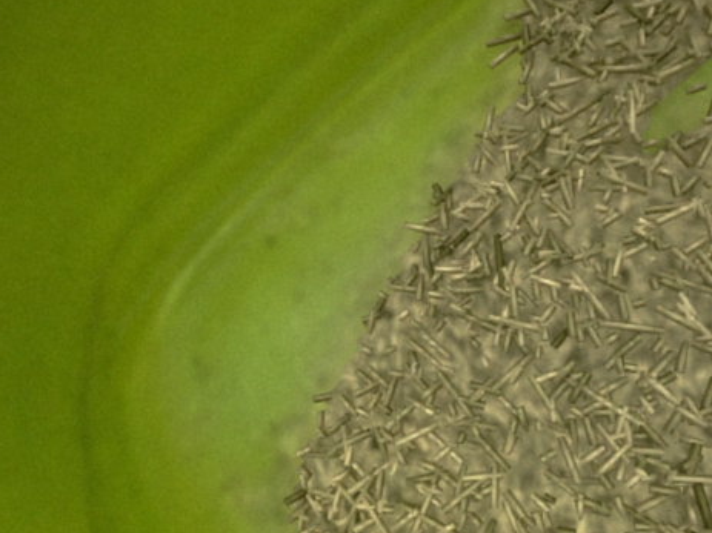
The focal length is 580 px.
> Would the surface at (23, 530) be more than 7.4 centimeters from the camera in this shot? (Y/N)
Y
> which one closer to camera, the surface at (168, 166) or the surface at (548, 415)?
the surface at (548, 415)
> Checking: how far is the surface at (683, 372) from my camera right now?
11.6 centimeters
